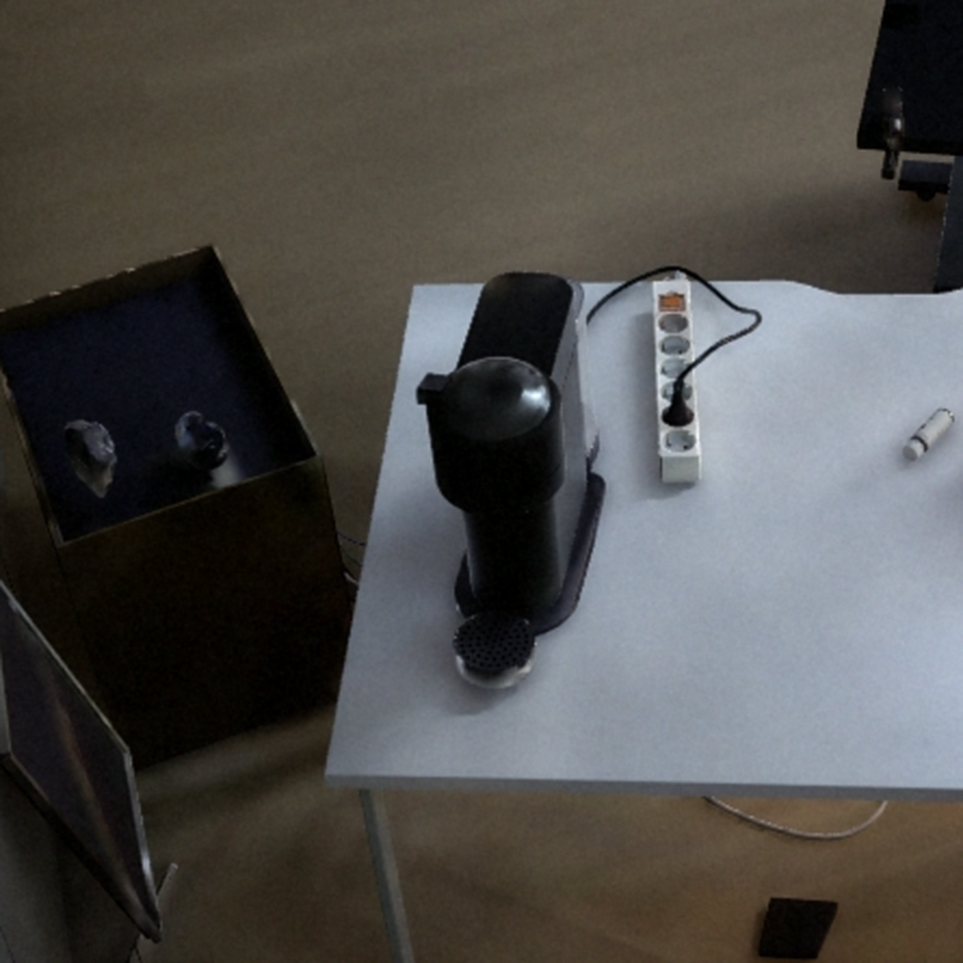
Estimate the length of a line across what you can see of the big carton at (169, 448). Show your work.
Actual span ≈ 73.6 cm
Edge pixels: (113, 275), (261, 726)
Span in pixels = √((261 − 113)² + (726 − 275)²) = 475 px
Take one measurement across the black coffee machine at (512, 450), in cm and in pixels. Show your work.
Actual span ≈ 37.9 cm
Edge pixels: (486, 283), (541, 633)
Span in pixels = √((541 − 486)² + (633 − 283)²) = 354 px
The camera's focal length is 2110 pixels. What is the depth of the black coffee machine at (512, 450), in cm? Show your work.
Depth = focal length × actual span / span in pixels = 2110 × 37.9 / 354 = 225.9 cm
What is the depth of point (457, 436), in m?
2.069
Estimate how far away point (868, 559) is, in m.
2.299
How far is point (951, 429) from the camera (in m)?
2.439
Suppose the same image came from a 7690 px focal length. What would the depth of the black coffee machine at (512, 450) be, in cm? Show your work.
Depth = focal length × actual span / span in pixels = 7690 × 37.9 / 354 = 823.3 cm
